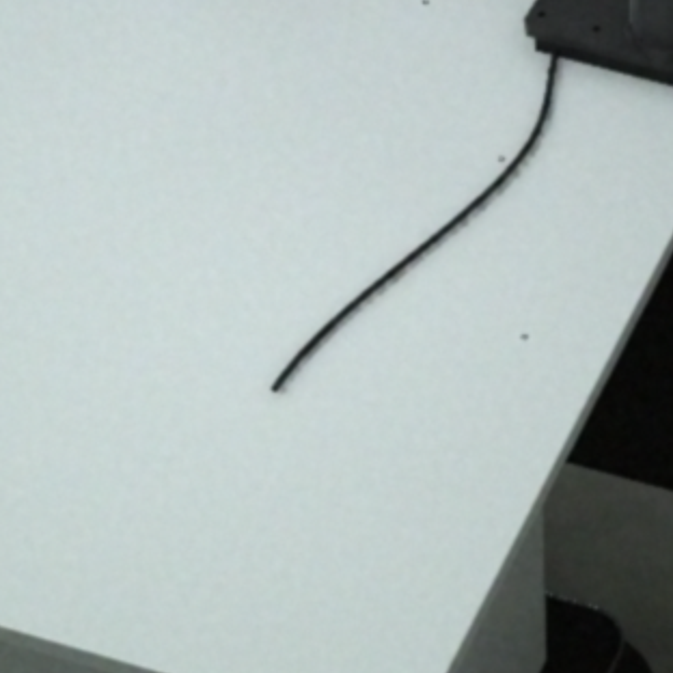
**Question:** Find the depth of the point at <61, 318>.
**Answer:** 2.85 m

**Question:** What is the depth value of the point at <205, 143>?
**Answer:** 2.96 m

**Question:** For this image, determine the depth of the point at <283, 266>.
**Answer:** 2.87 m

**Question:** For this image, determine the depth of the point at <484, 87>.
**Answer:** 2.98 m

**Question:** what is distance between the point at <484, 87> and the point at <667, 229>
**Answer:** 0.19 m

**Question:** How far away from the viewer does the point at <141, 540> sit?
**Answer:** 2.71 m

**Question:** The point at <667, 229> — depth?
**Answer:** 2.88 m

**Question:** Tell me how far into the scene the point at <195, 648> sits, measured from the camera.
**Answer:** 2.64 m

